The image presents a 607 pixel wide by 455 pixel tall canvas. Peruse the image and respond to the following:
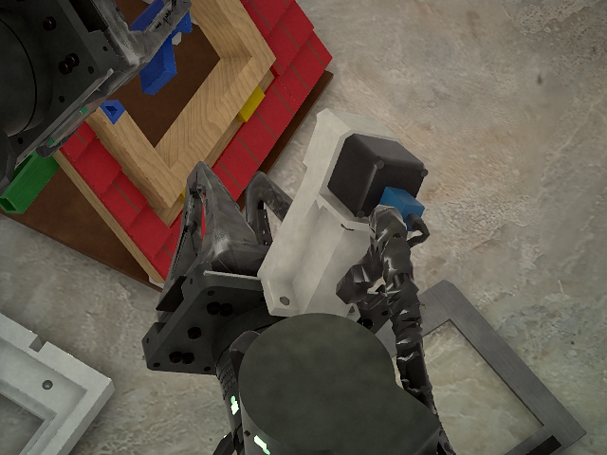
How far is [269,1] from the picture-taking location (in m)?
0.942

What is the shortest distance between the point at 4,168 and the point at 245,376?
0.522 feet

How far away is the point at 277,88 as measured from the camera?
0.953 metres

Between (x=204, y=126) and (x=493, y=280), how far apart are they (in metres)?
0.232

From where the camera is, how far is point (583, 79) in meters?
1.026

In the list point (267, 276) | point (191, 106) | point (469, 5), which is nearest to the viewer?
point (267, 276)

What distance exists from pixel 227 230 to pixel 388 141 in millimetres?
83

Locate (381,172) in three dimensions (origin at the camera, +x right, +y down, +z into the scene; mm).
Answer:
(32, -22, 524)

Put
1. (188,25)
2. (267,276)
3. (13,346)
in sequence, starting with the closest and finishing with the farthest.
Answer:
(267,276)
(188,25)
(13,346)

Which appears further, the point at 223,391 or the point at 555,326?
the point at 555,326

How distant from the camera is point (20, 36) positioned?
1.861 feet

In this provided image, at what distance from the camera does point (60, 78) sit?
22.60 inches

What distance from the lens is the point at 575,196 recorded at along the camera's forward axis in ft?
3.164

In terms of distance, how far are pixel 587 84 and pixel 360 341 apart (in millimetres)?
602

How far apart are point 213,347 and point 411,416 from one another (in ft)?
0.480

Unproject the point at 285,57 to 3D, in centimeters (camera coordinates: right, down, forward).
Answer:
(-1.4, -12.5, 95.5)

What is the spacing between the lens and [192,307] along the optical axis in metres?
0.557

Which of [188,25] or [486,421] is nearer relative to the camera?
[188,25]

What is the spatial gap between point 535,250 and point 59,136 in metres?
0.441

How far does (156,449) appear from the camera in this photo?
2.754 ft

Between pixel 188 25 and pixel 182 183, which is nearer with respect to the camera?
pixel 188 25

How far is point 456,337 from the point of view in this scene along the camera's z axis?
0.895 metres

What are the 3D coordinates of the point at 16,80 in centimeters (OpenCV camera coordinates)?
(-12.4, -6.4, 56.0)
